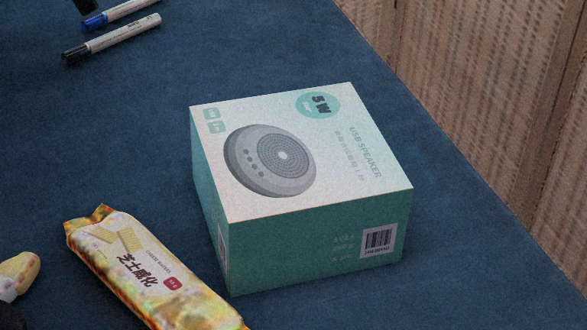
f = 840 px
> How far from the camera would you say point x=99, y=94 is?
1. 161.2 centimetres 2. 96.0 centimetres
2.
> How far from the camera would you say the white marker at pixel x=134, y=27 is?
1. 104.7 centimetres 2. 30.8 centimetres 3. 192.9 centimetres 4. 56.8 centimetres
1.
> How far from the camera would you say the yellow snack packet at pixel x=184, y=292 is?
1. 69.9 centimetres 2. 42.3 centimetres 3. 25.6 centimetres 4. 15.5 centimetres
1.
> How far from the camera would you say point x=230, y=218 is?
1. 321.2 centimetres 2. 67.7 centimetres 3. 147.4 centimetres
2.
> How far from the camera would you say point x=351, y=3 is?
1. 175.8 centimetres 2. 261.8 centimetres
1.
> How far from the camera would you say point x=533, y=178 is?
1. 138.6 centimetres 2. 69.8 centimetres
1.
